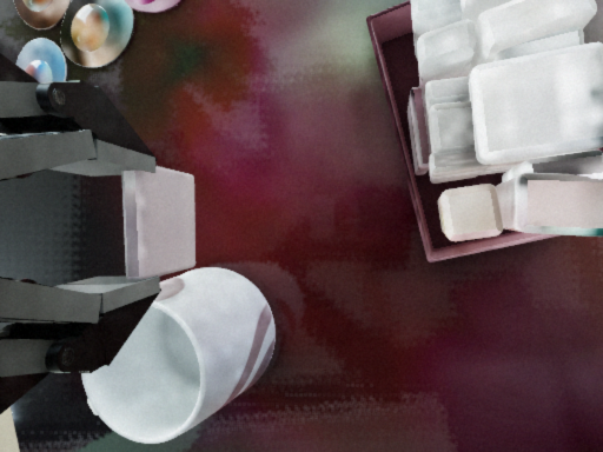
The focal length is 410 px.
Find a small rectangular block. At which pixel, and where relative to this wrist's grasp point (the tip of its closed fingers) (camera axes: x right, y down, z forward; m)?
(157,244), offset (0.013, 0.007, -0.001)

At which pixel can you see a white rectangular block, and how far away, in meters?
[442,120], 0.188 meters

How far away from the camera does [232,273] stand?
29.8cm

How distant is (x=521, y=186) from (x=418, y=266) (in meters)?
0.103

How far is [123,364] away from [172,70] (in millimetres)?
222

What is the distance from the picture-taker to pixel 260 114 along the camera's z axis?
0.302 m

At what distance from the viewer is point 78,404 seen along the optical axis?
36.1 cm

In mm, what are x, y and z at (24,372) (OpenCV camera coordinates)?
(-66, 35, 99)

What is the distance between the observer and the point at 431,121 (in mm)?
189

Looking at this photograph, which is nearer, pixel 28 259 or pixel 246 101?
pixel 246 101

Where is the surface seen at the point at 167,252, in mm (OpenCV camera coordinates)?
(-54, 11, 168)

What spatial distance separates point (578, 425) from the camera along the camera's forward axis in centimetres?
24.7

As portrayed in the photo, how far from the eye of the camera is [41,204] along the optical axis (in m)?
0.367

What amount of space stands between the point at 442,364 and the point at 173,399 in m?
0.185

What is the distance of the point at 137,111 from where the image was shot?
1.097ft

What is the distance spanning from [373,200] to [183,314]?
0.142 m

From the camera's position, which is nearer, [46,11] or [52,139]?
[52,139]

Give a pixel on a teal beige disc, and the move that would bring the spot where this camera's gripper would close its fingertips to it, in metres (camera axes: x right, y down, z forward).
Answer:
(107, 30), offset (-0.090, -0.161, 0.177)

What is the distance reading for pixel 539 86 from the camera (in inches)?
6.79

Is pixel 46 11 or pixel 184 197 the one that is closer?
pixel 184 197
